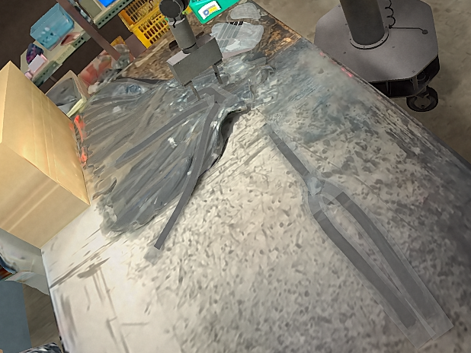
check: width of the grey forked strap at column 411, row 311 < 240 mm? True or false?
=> True.
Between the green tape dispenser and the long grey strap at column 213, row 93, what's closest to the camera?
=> The long grey strap, by the look of it.
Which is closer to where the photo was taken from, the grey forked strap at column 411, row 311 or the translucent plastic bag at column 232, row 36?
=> It looks like the grey forked strap is nearer.
